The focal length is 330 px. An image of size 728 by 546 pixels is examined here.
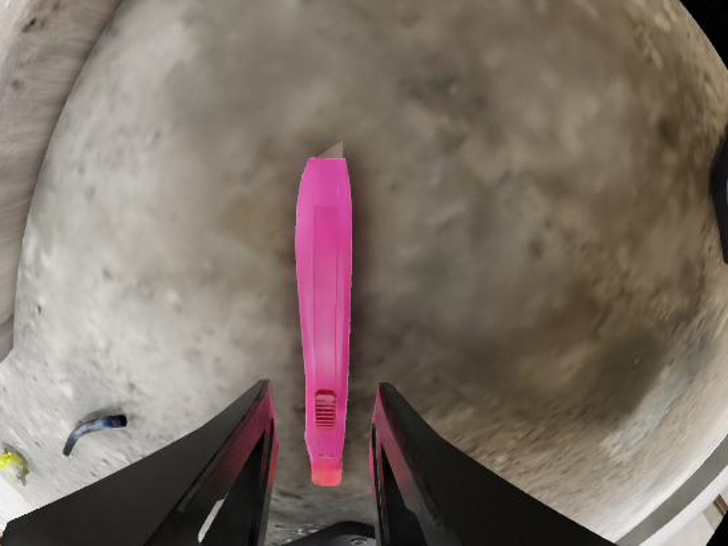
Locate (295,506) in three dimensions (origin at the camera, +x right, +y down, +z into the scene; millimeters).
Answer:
(-36, 130, 146)

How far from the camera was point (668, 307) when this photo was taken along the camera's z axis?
0.11 m

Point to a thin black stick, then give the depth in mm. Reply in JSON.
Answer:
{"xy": [72, 440], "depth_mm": 119}

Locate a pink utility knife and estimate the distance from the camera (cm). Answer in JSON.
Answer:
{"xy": [324, 352], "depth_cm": 9.9}

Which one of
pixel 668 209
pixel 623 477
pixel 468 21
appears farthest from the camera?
pixel 623 477

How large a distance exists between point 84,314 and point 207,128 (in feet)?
0.30

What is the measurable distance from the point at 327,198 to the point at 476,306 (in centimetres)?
5.9

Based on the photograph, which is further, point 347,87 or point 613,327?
point 613,327

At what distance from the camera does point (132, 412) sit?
0.12 meters

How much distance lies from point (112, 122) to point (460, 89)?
0.10 m

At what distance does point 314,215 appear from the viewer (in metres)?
0.08

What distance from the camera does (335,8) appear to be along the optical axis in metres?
0.07

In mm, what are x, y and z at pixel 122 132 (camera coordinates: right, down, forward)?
(-73, -43, 74)

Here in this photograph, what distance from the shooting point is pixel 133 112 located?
0.07 meters

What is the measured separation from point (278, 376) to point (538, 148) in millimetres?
114

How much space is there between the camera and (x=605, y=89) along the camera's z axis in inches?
3.01

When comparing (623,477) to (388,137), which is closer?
(388,137)

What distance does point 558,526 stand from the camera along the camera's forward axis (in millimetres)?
29

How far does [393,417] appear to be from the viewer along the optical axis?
0.232ft
